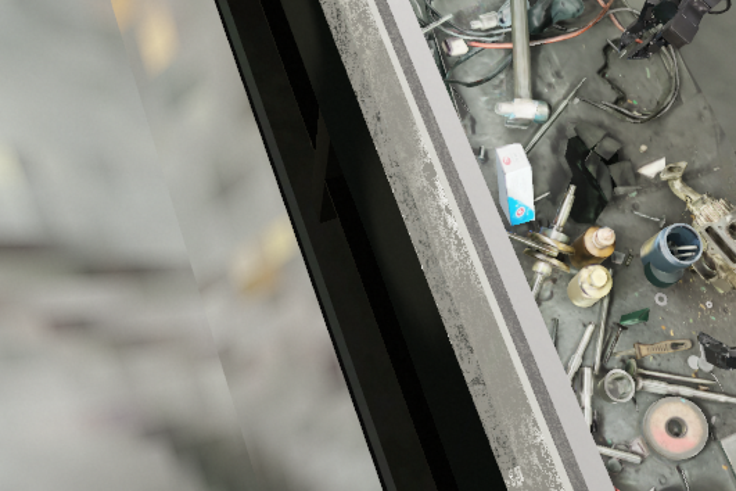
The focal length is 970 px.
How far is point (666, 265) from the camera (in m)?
1.622
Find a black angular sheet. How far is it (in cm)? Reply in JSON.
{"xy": [592, 164], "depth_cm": 169.7}
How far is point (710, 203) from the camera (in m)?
1.683
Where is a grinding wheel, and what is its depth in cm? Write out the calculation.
Location: (667, 412)
Edge pixels: (643, 428), (708, 428)
Size in pixels = 708 − 643 = 65 px
Actual size ≈ 10.2 cm
Depth = focal length × actual size / size in pixels = 970 × 10.2 / 65 = 152.2 cm
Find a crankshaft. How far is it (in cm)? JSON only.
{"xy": [548, 248], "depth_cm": 160.9}
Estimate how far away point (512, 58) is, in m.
1.789
